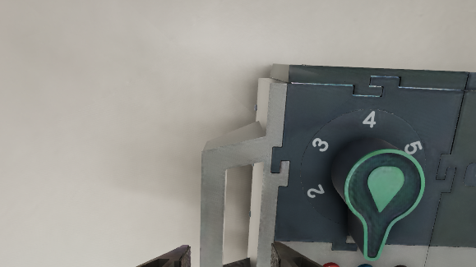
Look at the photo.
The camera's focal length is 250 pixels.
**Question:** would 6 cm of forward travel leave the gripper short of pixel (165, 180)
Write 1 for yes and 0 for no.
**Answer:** 1

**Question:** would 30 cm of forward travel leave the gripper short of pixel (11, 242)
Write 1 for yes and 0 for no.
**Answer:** 0

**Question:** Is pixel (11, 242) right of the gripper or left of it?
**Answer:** Left

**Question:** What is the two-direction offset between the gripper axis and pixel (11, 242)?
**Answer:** Left: 23.2 cm and down: 7.8 cm

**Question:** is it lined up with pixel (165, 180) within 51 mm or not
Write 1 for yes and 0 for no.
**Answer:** 0

